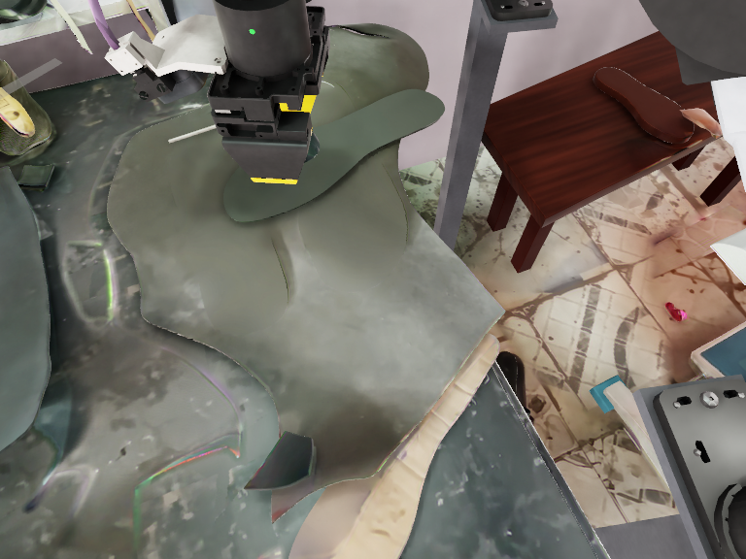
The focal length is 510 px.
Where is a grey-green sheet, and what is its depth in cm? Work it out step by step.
Pixel: (375, 298)
Endpoints: (193, 340), (415, 209)
Span in the image = √((415 - 193)² + (340 - 209)²) = 258 px
True span ≈ 22.5 cm
Depth = focal length · true span / span in the image = 510 · 22.5 / 258 = 44.5 cm
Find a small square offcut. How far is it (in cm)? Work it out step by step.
Pixel: (27, 180)
Endpoints: (20, 177), (51, 176)
Span in the image = √((51 - 20)² + (177 - 176)²) = 31 px
True span ≈ 3.1 cm
Depth = focal length · true span / span in the image = 510 · 3.1 / 31 = 51.0 cm
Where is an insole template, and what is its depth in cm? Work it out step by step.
Pixel: (419, 104)
Endpoints: (225, 210), (437, 97)
Span in the image = √((437 - 225)² + (210 - 97)²) = 240 px
True span ≈ 25.1 cm
Depth = focal length · true span / span in the image = 510 · 25.1 / 240 = 53.3 cm
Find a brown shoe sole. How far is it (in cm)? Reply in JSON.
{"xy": [642, 104], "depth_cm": 97.4}
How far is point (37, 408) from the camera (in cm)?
34.9
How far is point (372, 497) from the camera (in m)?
0.36
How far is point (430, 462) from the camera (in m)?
0.37
